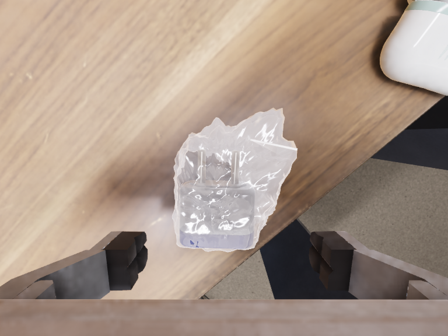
Pointing the fingers straight at the point at (320, 85) calls for a shift of 5 centimetres right and 8 centimetres up.
The along-axis distance from the fingertips to the adapter works out to 1 centimetre.
Right now, the point at (105, 129) is 10 centimetres from the gripper tips.
In the wrist camera image, pointing straight at the adapter requires the gripper to move up.
With respect to the fingers, the point at (296, 41) is located on the right.
The fingertips would draw level with the point at (320, 85) after a forward move of 3 centimetres.
The z-distance from the camera to the point at (296, 41) is 11 centimetres.
